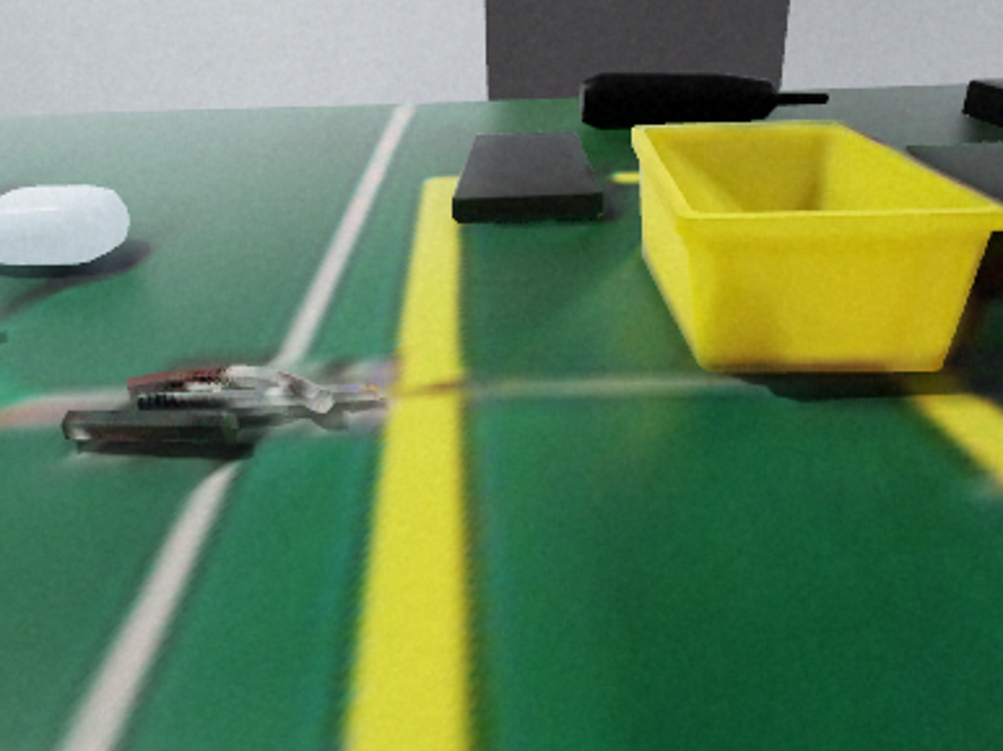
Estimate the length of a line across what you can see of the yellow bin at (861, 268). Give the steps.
Physical size ≈ 13.1 cm
Opposite edges: (641, 245), (987, 245)
Size in the image = 987 - 641 = 346 px
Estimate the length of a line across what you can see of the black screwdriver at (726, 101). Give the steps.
Physical size ≈ 19.7 cm
Opposite edges: (579, 101), (828, 101)
Size in the image = 828 - 579 = 249 px
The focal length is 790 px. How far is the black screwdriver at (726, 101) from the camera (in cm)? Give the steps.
Distance from the camera = focal length * physical size / size in the image = 790 * 19.7 / 249 = 62.5 cm
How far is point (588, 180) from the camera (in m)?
0.436
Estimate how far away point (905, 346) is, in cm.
25.8
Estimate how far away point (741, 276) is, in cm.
24.8
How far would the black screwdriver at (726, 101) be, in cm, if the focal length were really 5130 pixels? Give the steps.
Distance from the camera = focal length * physical size / size in the image = 5130 * 19.7 / 249 = 405.9 cm
